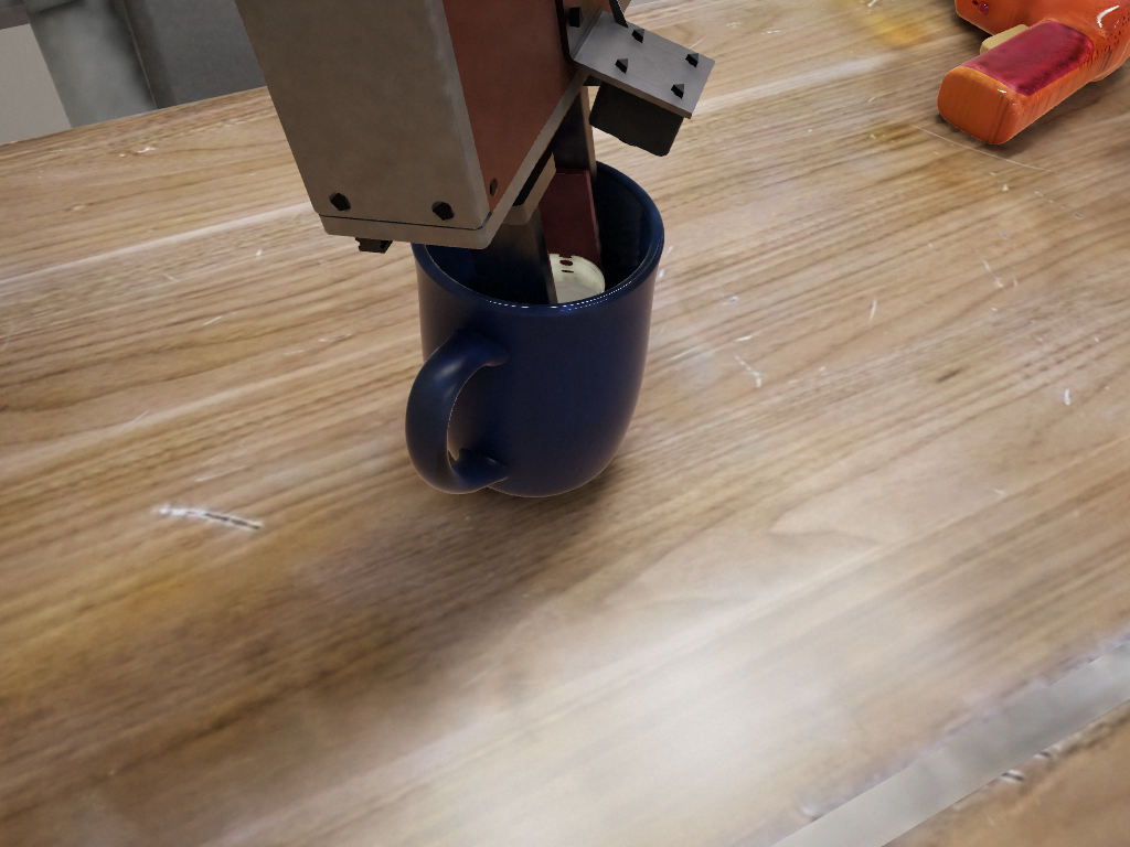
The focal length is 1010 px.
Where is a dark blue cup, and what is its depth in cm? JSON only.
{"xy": [563, 374], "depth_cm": 31.8}
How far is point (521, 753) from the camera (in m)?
0.321
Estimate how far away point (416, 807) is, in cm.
30.9
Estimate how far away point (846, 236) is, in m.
0.492
